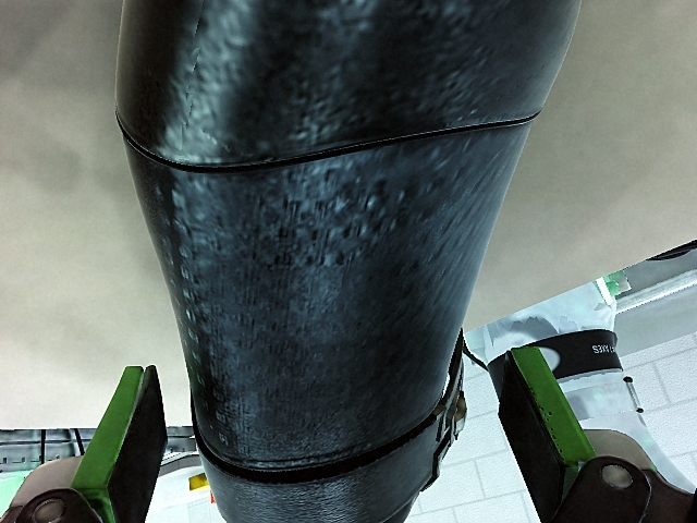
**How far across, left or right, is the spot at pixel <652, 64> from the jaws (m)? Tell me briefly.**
I'd say 0.089 metres to the right.

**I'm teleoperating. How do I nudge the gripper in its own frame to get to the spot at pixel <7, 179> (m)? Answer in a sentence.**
It's 0.081 metres to the left, 0.047 metres up and 0.015 metres forward.

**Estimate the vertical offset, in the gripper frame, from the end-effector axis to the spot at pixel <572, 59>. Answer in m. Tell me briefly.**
It's 0.073 metres up in the gripper's frame.

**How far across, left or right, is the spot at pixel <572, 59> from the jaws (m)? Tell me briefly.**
I'd say 0.063 metres to the right.

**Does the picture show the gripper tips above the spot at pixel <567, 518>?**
Yes.

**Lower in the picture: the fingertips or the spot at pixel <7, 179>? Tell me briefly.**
The fingertips are lower in the picture.

